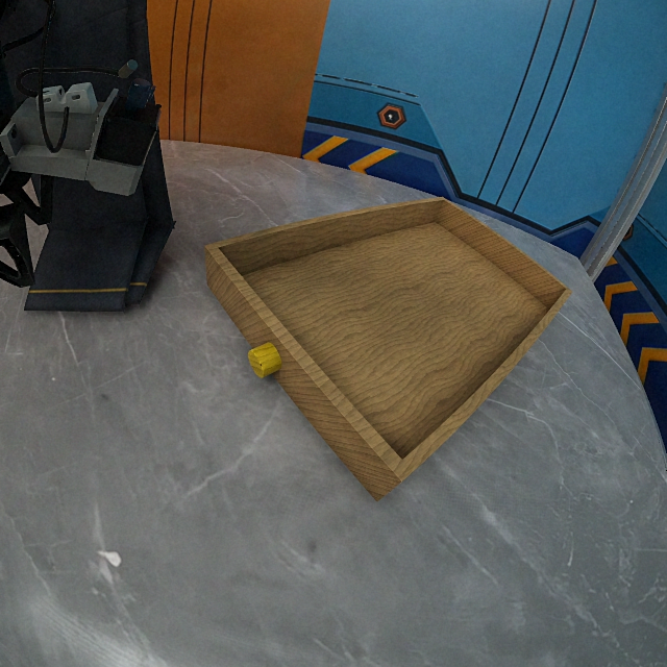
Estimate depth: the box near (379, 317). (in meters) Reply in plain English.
0.266 m or so.
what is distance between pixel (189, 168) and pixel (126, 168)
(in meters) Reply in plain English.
Around 0.344 m.
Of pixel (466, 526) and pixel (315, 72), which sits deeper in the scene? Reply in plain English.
It's pixel (315, 72).
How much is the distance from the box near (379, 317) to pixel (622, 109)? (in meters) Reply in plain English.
About 0.580 m.
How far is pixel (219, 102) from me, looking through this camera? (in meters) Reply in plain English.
About 0.468 m from the camera.
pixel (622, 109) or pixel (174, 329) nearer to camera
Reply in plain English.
Pixel (174, 329), it seems.
